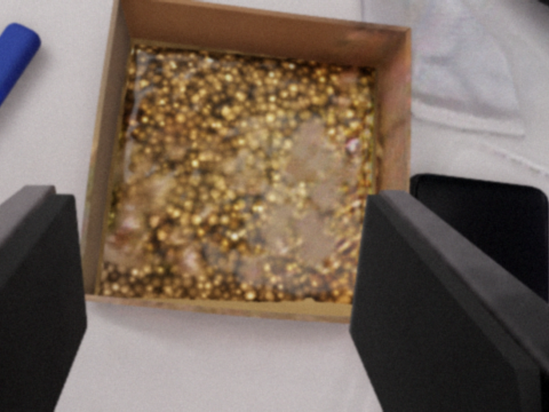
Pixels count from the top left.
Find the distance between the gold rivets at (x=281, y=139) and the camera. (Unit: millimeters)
around 264 mm
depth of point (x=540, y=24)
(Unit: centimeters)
around 30.8 cm
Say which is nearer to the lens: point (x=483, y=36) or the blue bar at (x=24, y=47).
the blue bar at (x=24, y=47)
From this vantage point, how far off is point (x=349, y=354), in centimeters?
around 25.2 cm
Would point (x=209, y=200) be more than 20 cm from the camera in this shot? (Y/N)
Y
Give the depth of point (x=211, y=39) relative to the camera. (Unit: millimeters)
around 265 mm
